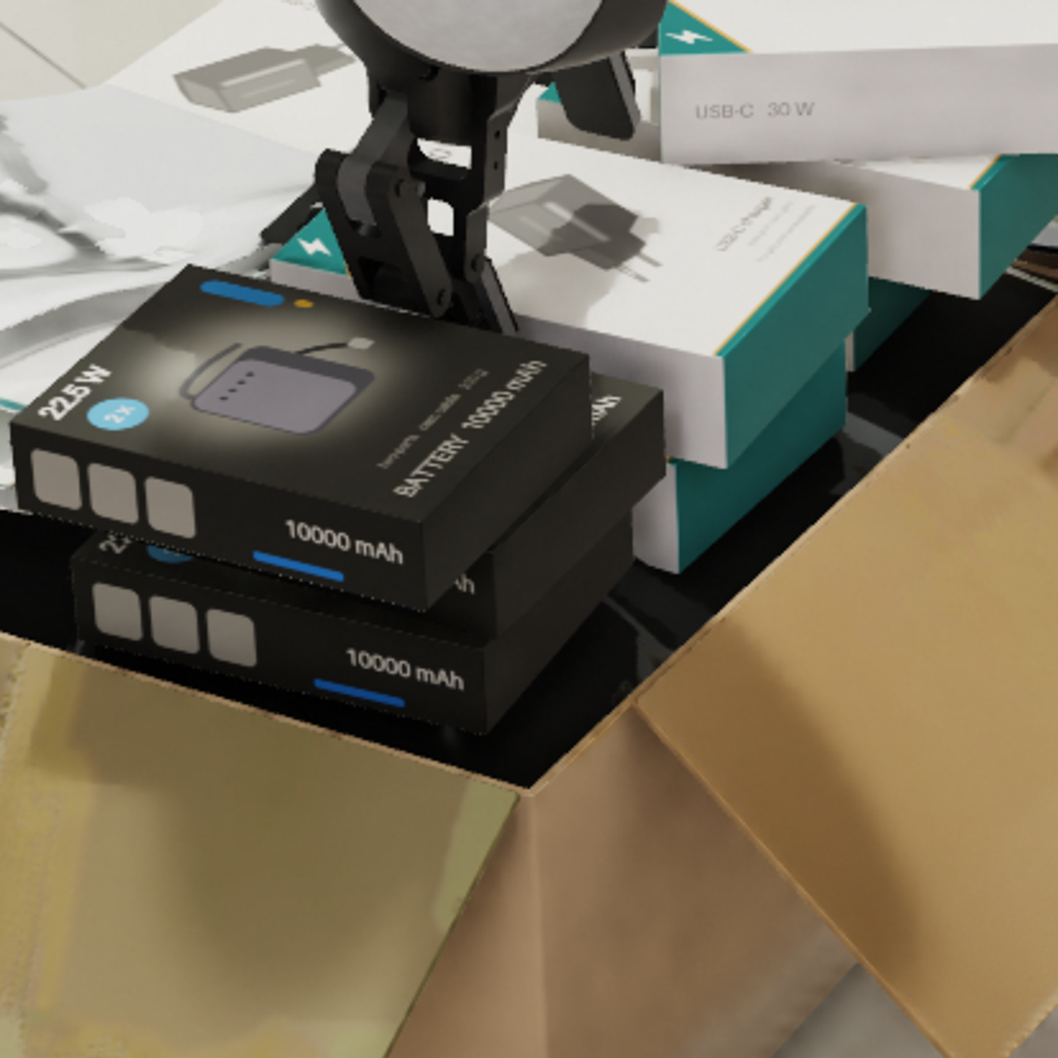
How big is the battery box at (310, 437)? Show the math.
True span ≈ 14.0 cm
Opposite edges: (56, 380), (545, 491)
Span in pixels = √((545 − 56)² + (491 − 380)²) = 501 px
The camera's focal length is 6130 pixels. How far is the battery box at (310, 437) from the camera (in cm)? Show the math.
Distance from the camera = focal length × true span ÷ span in pixels = 6130 × 14.0 ÷ 501 = 171.3 cm
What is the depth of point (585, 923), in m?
1.710
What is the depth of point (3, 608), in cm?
179.1
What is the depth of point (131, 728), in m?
1.722
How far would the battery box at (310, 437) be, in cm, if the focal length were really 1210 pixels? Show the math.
Distance from the camera = focal length × true span ÷ span in pixels = 1210 × 14.0 ÷ 501 = 33.8 cm
